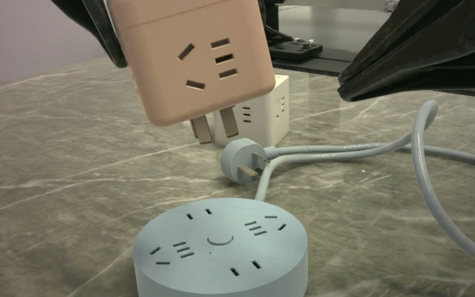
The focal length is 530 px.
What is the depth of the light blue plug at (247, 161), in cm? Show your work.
Real span ≈ 3.6 cm
Endpoints: (241, 184), (253, 141)
Span in pixels = sqrt((253 - 241)^2 + (184 - 141)^2) = 45 px
Distance = focal length * real span / span in pixels = 530 * 3.6 / 45 = 42.4 cm
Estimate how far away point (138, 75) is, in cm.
21.2
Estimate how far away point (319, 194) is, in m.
0.41
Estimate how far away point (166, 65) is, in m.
0.21
